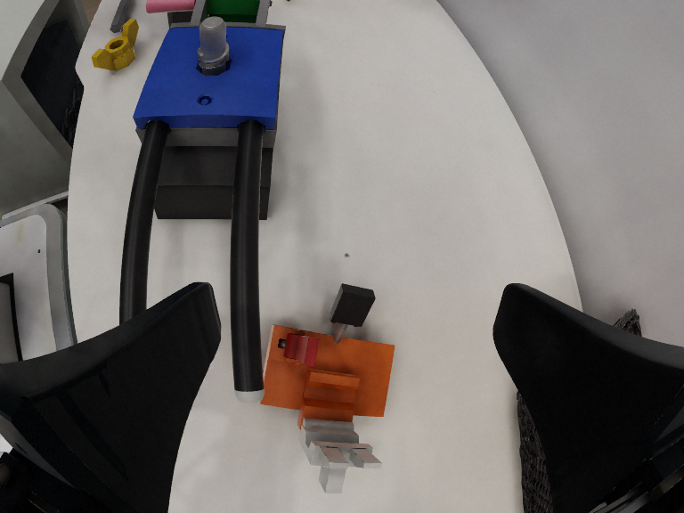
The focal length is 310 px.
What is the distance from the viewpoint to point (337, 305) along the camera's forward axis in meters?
0.191

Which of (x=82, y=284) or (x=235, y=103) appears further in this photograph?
(x=82, y=284)

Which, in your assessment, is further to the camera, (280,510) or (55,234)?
(55,234)

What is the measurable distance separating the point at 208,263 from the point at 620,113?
0.474 m

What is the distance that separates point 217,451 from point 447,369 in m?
0.211

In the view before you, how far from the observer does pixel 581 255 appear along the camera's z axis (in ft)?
1.103

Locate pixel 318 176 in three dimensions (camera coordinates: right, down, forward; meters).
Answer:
(-0.021, -0.071, 0.264)

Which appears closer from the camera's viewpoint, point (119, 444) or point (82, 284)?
point (119, 444)

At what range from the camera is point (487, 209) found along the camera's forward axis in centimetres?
31.8

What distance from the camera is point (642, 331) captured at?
0.248 m

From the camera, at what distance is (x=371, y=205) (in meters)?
0.273

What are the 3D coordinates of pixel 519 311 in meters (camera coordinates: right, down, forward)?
(0.053, 0.016, 0.080)

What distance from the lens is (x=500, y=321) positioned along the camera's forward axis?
9.0cm

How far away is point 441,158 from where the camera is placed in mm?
314

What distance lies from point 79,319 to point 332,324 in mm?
211

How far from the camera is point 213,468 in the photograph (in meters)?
0.183

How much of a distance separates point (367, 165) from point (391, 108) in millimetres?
89
